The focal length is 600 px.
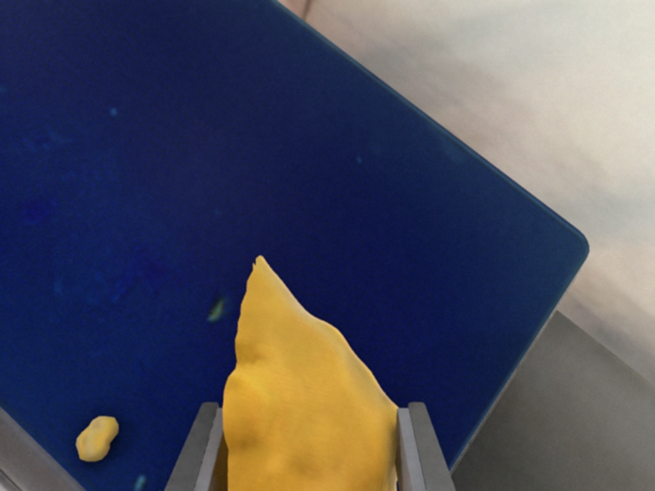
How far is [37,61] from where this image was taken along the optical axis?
10.43 inches

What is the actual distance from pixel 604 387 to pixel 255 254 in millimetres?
257

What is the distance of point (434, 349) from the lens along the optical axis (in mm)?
242

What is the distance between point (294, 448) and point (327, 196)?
5.65 inches

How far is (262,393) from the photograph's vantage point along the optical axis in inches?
5.50

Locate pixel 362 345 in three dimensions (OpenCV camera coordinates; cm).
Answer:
(1.4, 3.9, 23.6)

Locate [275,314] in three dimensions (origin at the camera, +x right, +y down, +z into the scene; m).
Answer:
(-0.014, 0.018, 0.160)

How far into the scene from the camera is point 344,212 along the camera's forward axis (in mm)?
262

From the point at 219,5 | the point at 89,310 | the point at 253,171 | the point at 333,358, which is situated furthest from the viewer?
the point at 219,5

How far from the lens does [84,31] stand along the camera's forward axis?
0.909ft

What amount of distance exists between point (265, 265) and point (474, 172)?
0.478 ft

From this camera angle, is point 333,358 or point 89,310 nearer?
point 333,358

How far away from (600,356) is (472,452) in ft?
0.370

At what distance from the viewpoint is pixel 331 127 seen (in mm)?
281

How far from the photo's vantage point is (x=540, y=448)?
0.351m

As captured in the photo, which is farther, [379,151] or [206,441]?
[379,151]

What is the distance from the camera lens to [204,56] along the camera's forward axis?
285 millimetres
